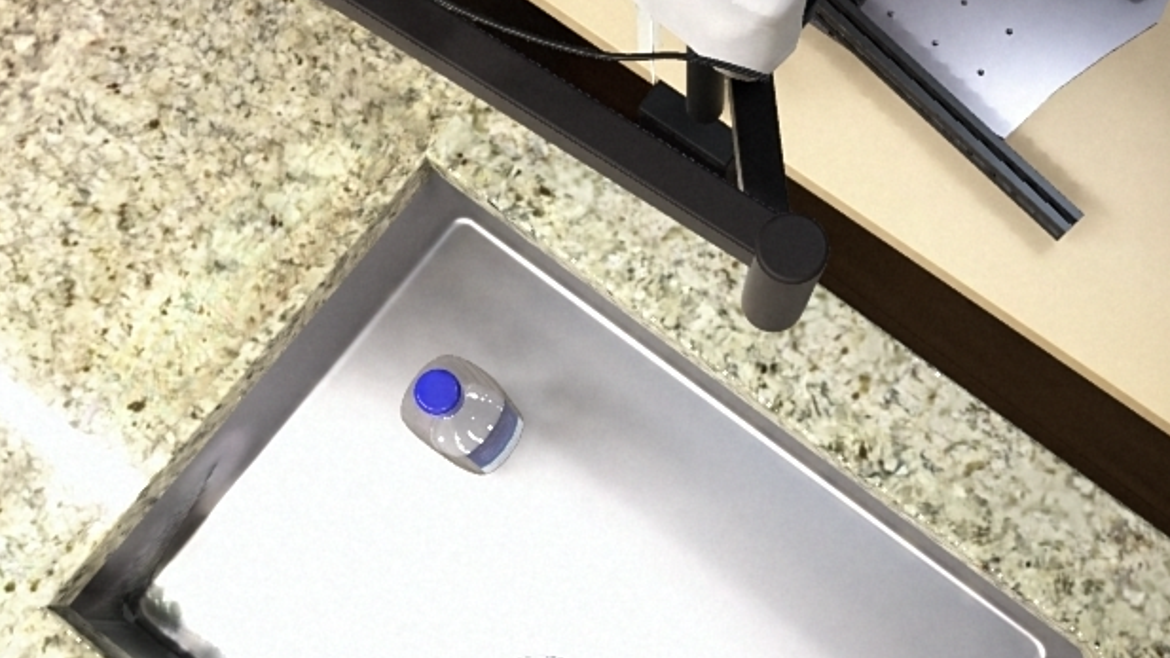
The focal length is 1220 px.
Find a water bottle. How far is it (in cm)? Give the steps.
Position in the image: (486, 404)
Edges: (436, 451), (491, 377)
Apparent span = √((491 - 436)² + (451 - 377)²) = 92 px
Actual span ≈ 6.3 cm
Depth = focal length × actual span / apparent span = 1220 × 6.3 / 92 = 83.5 cm
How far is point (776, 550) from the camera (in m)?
0.956
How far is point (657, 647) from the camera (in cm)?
94.0
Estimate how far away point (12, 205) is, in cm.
81.3
